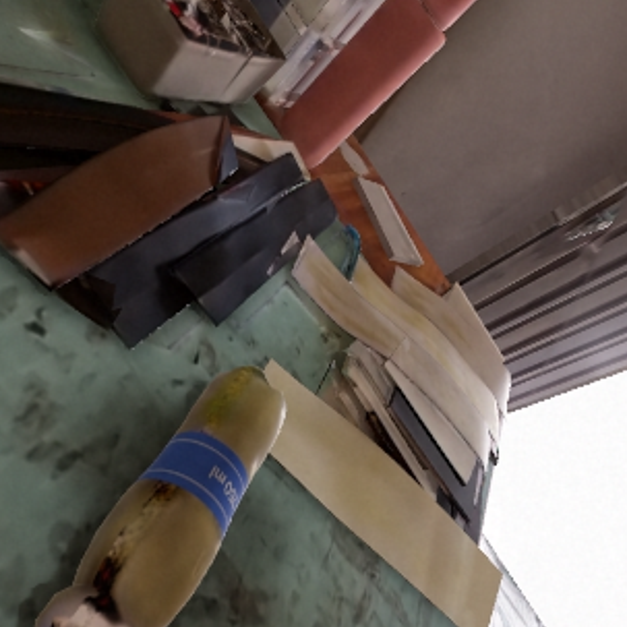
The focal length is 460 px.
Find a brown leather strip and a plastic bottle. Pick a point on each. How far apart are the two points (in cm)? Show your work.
Brown leather strip: at (73, 228), depth ≈ 24.1 cm
Plastic bottle: at (214, 456), depth ≈ 20.2 cm
Difference across the image ≈ 13.8 cm
Depth difference = 24.1 - 20.2 = 3.9 cm
Straight-line distance = sqrt(difference across the image^2 + depth difference^2) = sqrt(13.8^2 + 3.9^2) = 14.3 cm
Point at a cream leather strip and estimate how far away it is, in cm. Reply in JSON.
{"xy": [448, 578], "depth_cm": 35.2}
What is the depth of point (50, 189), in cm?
24.0
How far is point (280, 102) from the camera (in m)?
0.54
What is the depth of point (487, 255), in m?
1.16
